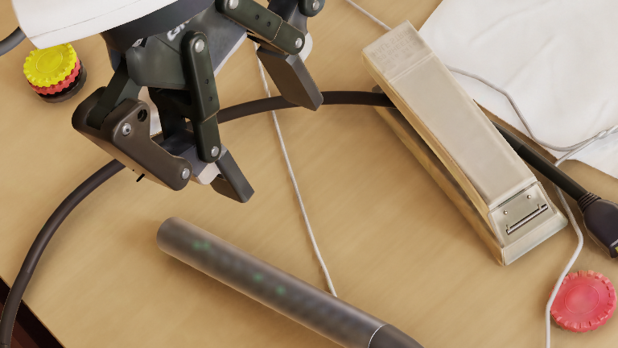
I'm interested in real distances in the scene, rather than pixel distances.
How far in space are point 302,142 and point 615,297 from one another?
0.207m

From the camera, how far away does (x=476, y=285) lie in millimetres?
885

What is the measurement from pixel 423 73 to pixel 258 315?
0.483ft

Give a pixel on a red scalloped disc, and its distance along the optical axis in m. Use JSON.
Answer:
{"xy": [66, 83], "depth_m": 1.048}

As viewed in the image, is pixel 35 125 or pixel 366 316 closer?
pixel 366 316

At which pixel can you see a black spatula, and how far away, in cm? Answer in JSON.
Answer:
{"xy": [238, 275], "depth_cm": 90.5}

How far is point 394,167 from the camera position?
945 millimetres

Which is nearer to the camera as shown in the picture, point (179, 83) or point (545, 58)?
point (179, 83)

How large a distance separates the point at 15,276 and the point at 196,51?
0.260 metres

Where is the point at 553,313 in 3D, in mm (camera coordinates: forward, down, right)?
(856, 66, 115)

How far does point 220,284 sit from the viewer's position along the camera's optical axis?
93.7 centimetres

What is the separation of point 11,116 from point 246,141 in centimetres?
15.8

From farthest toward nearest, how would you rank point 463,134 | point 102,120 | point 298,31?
point 463,134, point 298,31, point 102,120

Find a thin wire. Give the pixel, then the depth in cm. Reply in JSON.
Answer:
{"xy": [614, 130], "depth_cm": 90.5}

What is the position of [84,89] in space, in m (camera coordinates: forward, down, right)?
(1.055, -0.049, -0.130)

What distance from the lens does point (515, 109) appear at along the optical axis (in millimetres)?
934

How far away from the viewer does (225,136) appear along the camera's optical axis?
39.24 inches

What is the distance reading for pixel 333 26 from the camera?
3.341ft

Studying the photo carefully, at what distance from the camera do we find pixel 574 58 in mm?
945

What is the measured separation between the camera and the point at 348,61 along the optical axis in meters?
1.000
